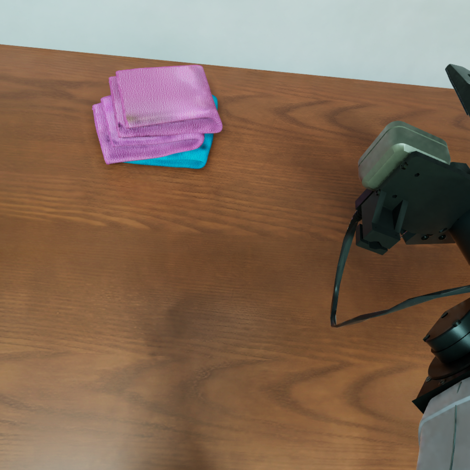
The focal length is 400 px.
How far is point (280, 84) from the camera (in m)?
0.75
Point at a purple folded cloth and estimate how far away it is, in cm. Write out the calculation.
Pixel: (136, 105)
Endpoints: (112, 103), (212, 98)
Apparent span = √((212 - 112)² + (103 - 98)²) = 100 px
Actual span ≈ 15.2 cm
Depth = focal length · actual span / apparent span = 400 · 15.2 / 100 = 60.8 cm
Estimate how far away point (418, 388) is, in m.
0.53
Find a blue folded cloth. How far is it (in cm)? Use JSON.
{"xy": [175, 161], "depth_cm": 64.0}
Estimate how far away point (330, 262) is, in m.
0.60
